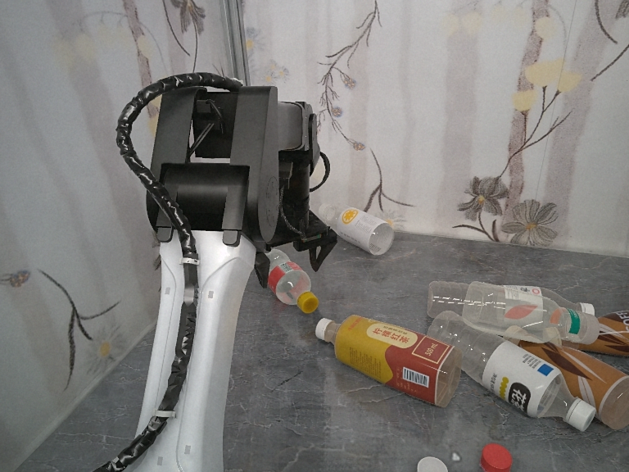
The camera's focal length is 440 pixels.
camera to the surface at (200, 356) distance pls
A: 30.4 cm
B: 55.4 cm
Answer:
A
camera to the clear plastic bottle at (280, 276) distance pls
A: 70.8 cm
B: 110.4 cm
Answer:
A
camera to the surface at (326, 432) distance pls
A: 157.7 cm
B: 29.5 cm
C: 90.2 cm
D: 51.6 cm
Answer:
D
